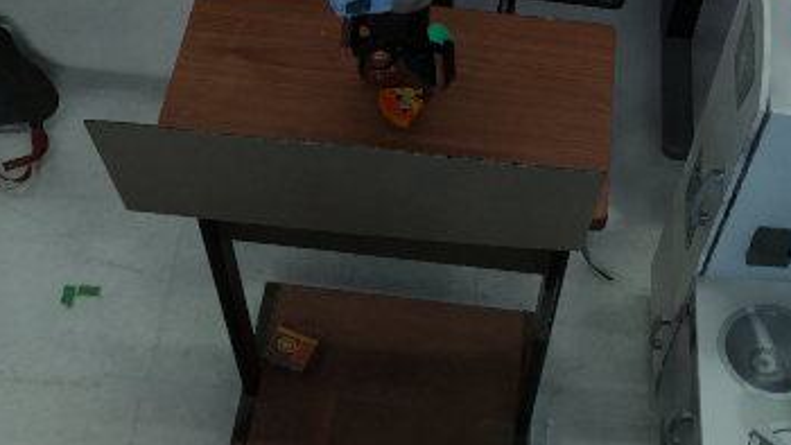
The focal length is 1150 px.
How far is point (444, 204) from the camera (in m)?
1.413
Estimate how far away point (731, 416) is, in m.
1.661
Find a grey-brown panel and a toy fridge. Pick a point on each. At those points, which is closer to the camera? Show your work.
Grey-brown panel: pixel (369, 197), depth ≈ 141.5 cm
Toy fridge: pixel (726, 143), depth ≈ 162.3 cm
Depths: 141.5 < 162.3
Closer: grey-brown panel
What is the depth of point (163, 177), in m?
1.419
